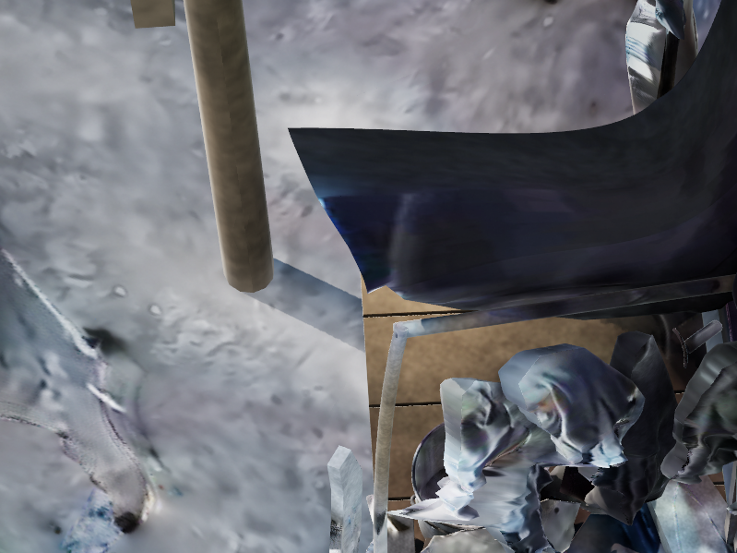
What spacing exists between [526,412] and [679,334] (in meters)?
0.92

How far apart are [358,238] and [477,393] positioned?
307 mm

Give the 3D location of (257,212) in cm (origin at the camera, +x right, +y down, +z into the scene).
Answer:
(-20.8, -12.0, 562.4)

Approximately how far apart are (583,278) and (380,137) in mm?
573

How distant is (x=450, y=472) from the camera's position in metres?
4.40

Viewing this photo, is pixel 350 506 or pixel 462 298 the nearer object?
pixel 462 298

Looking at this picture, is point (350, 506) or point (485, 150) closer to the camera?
point (485, 150)

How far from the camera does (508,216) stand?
13.286 ft

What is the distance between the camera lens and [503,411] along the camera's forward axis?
14.017 feet

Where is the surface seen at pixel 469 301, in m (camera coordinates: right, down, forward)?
(0.145, 0.036, 4.314)

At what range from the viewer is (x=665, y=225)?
13.557 feet

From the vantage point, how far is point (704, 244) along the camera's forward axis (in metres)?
4.25

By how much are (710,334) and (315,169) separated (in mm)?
1437

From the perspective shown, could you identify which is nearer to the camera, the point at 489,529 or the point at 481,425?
the point at 481,425

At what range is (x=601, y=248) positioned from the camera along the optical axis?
418.1 cm

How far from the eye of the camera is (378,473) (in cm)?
455.1

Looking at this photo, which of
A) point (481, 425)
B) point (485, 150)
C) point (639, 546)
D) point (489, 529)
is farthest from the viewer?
point (639, 546)

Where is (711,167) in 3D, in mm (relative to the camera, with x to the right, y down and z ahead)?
(463, -147, 4032)

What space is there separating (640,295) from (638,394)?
0.473 feet

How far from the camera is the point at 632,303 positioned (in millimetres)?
4303

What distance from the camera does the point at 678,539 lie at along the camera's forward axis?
498.2 centimetres

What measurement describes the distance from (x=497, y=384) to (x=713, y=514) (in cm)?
89.2

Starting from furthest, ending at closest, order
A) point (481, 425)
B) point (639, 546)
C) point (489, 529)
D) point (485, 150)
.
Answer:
point (639, 546) > point (489, 529) > point (481, 425) > point (485, 150)
